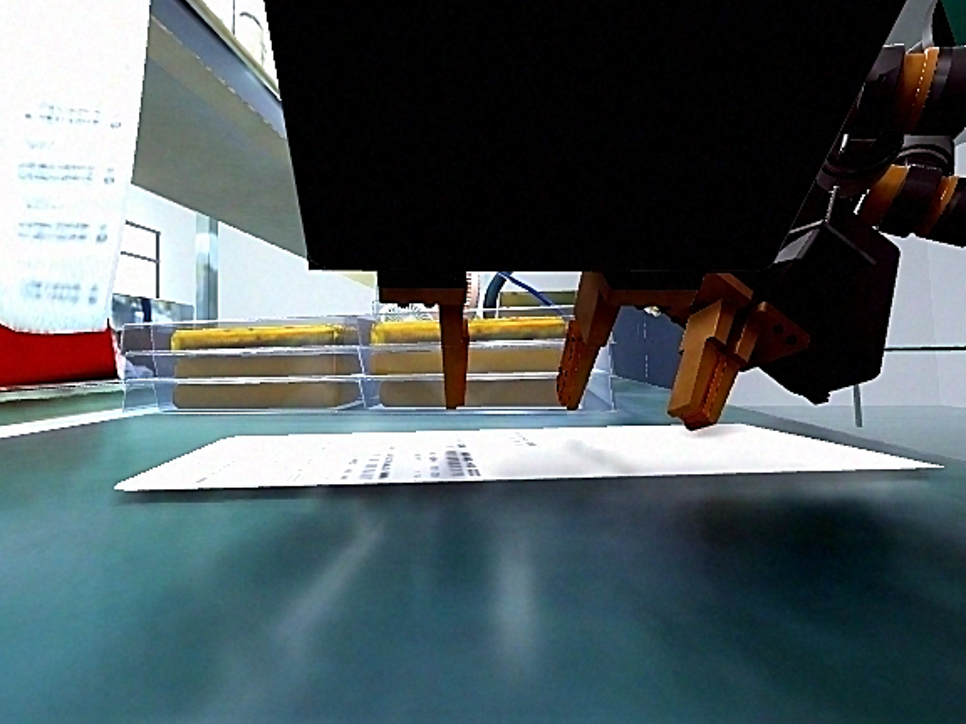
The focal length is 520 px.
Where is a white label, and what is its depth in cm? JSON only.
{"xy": [487, 441], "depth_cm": 21.1}
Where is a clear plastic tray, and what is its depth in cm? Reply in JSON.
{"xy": [252, 341], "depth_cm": 37.0}
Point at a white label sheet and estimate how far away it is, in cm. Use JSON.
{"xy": [572, 461], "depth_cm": 16.9}
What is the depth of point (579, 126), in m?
0.125
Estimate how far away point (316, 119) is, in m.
0.123
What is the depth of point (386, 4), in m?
0.109
